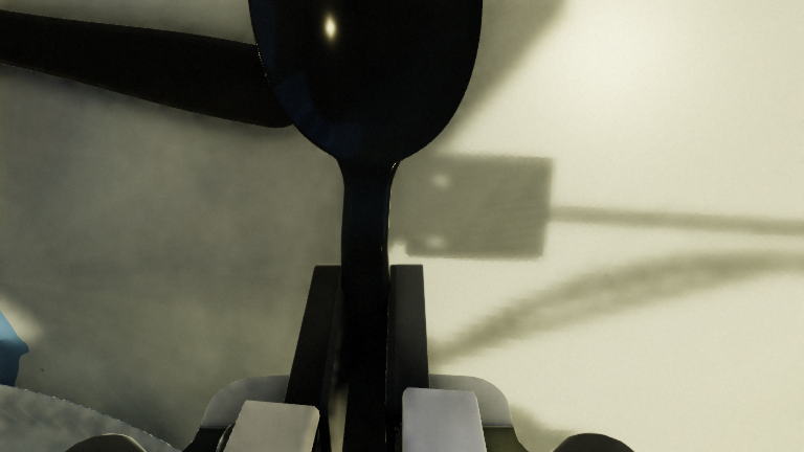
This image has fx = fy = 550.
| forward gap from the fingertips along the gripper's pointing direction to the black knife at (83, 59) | 0.041 metres |
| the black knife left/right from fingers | 0.069 metres left |
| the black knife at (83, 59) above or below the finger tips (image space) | above |
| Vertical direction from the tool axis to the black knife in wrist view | up |
